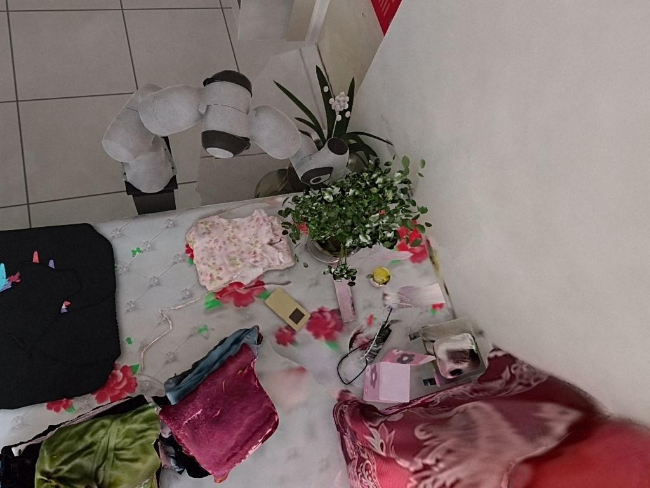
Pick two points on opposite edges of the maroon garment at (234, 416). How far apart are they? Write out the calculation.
True span ≈ 22.7 cm
Endpoints: (205, 378), (258, 447)
Span in pixels = √((258 − 205)² + (447 − 378)²) = 87 px
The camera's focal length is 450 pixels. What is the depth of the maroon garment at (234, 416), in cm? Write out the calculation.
Depth = focal length × true span ÷ span in pixels = 450 × 22.7 ÷ 87 = 117.4 cm
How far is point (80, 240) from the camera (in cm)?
147.8
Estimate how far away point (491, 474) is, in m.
1.031
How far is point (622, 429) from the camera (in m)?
1.060
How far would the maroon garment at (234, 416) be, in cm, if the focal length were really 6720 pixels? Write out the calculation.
Depth = focal length × true span ÷ span in pixels = 6720 × 22.7 ÷ 87 = 1753.4 cm
